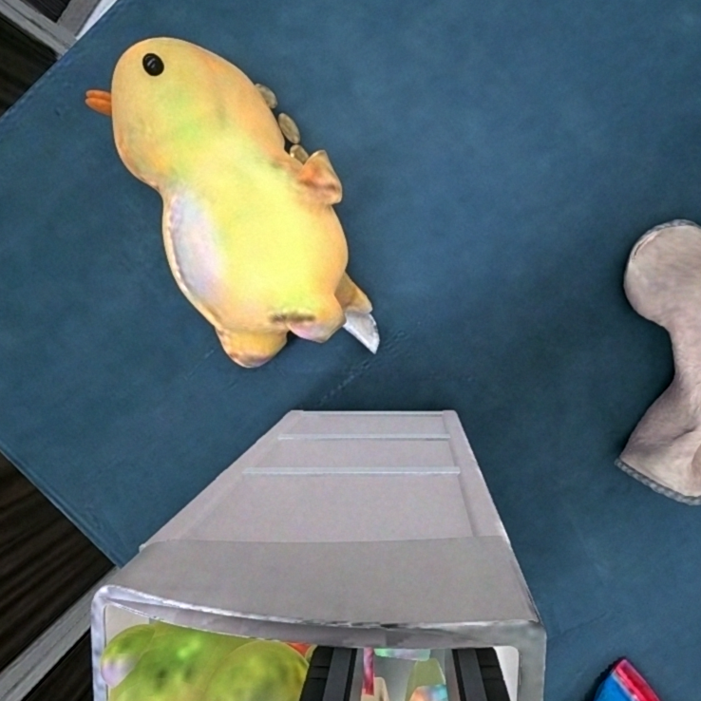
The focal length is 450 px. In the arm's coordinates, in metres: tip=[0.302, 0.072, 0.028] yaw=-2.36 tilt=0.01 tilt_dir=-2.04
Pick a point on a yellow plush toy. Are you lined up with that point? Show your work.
Yellow plush toy: pixel (252, 279)
Spot straight below the gripper: (404, 633)
Gap right in the image ≈ -0.092 m
Gap up in the image ≈ 0.122 m
Image right, in the arm's axes = (cos(yaw), sin(yaw)) = (cos(-2.36), sin(-2.36)) = (-0.710, -0.704)
Image up, in the arm's axes = (-sin(yaw), cos(yaw)) = (0.704, -0.710)
Move = gap right × image right + gap up × image up = -0.092 × (-0.710, -0.704) + 0.122 × (0.704, -0.710) = (0.151, -0.022) m
New position = tip + move = (0.302, 0.072) + (0.151, -0.022) = (0.453, 0.050) m
Length of the move = √(0.151² + (-0.022)²) = 0.153 m
Lined up (within 0.02 m)? 0.153 ≥ 0.02, so no
